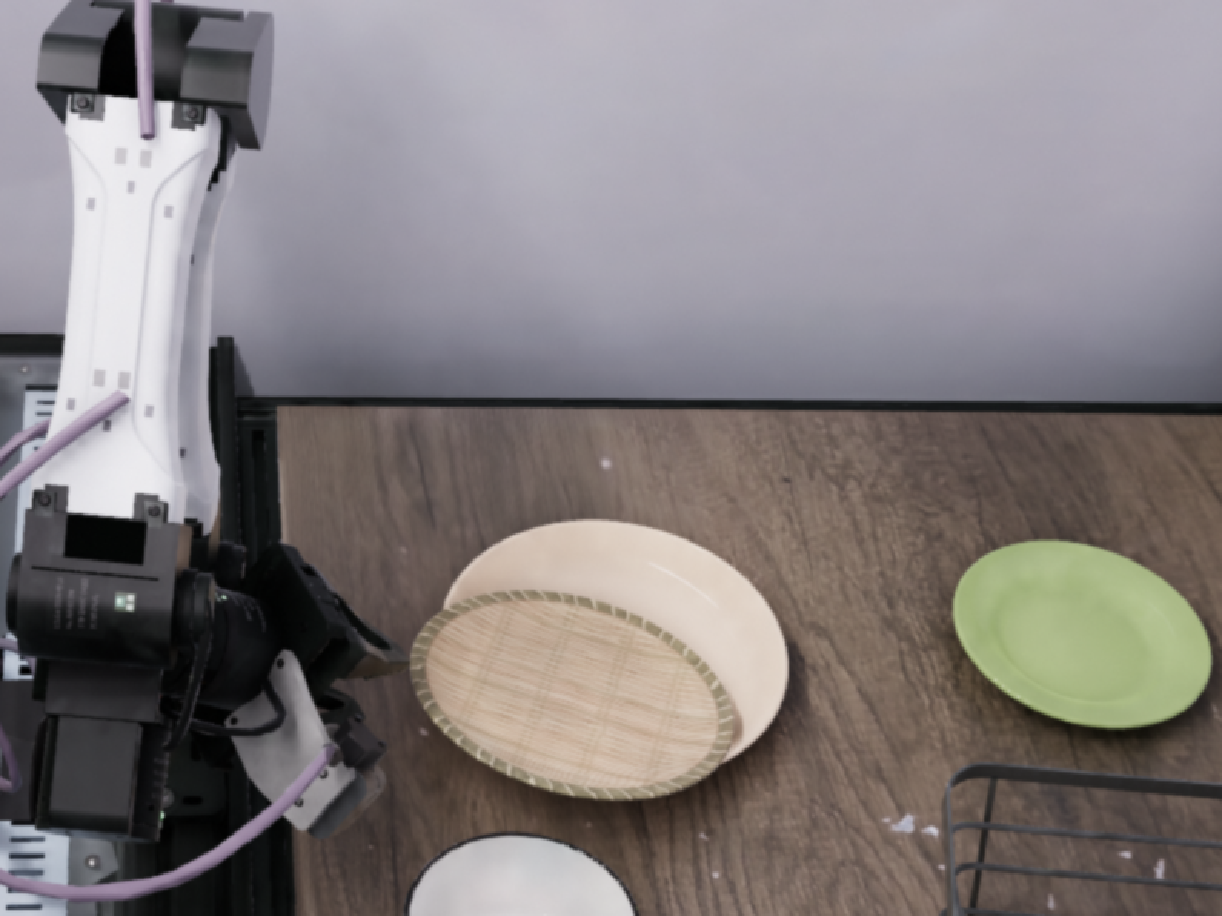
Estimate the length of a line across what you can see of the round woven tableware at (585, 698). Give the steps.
Real size: about 18.2 cm
Opposite edges: (412, 649), (731, 740)
Size in pixels = sqrt((731 - 412)^2 + (740 - 649)^2) = 332 px
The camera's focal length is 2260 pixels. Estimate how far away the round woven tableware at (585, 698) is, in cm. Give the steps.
Depth = focal length * real size / size in pixels = 2260 * 18.2 / 332 = 123.9 cm
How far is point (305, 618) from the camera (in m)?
1.095
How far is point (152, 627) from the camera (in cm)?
96.2
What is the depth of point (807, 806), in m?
1.244
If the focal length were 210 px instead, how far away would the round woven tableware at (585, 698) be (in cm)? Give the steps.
Depth = focal length * real size / size in pixels = 210 * 18.2 / 332 = 11.5 cm
